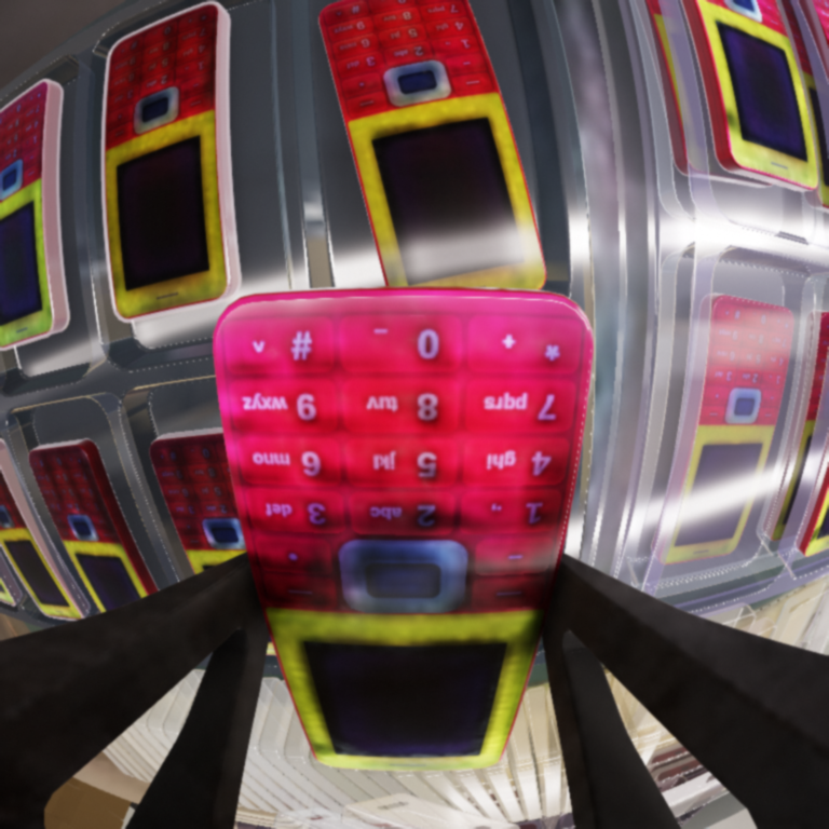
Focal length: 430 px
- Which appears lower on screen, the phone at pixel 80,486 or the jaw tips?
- The jaw tips
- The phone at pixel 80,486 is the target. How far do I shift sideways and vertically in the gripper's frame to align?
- Left 156 mm, down 29 mm
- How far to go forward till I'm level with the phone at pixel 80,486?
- 77 mm
